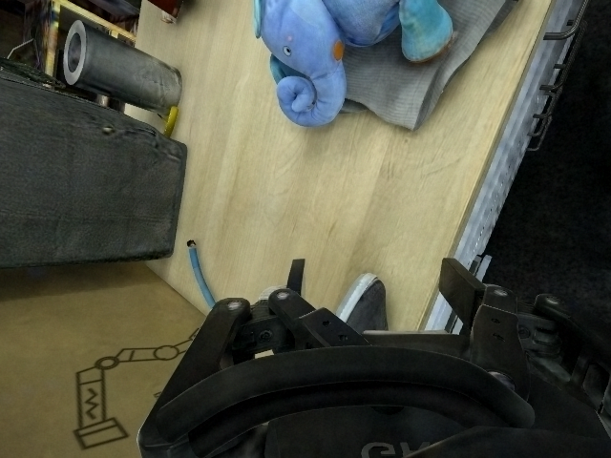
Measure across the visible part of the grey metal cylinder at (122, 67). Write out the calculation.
Physical span ≈ 10.0 cm
Endpoints: (109, 97), (133, 46)
Apparent span = sqrt((133 - 109)^2 + (97 - 46)^2) = 56 px
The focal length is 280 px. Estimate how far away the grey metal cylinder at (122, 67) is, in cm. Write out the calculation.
Distance from the camera = focal length * physical span / apparent span = 280 * 10.0 / 56 = 50.0 cm
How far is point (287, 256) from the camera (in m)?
0.418
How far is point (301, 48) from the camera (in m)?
0.272
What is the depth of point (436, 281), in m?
0.306
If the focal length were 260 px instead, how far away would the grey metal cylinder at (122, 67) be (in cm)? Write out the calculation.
Distance from the camera = focal length * physical span / apparent span = 260 * 10.0 / 56 = 46.4 cm
